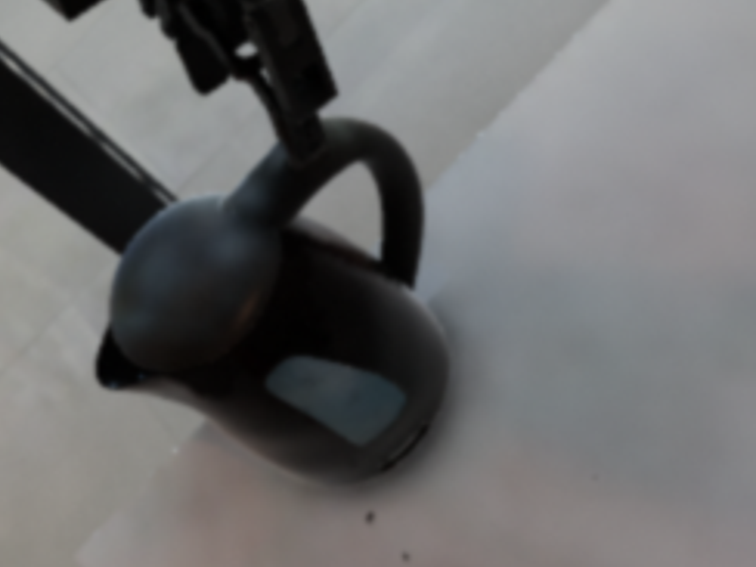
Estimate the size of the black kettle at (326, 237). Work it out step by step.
Real size ~ 20.7 cm
Edge pixels: (229, 438), (380, 127)
Size in the image = sqrt((380 - 229)**2 + (438 - 127)**2) = 346 px
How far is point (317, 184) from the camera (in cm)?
57.8
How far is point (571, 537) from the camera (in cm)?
61.1
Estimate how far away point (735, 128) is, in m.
0.681
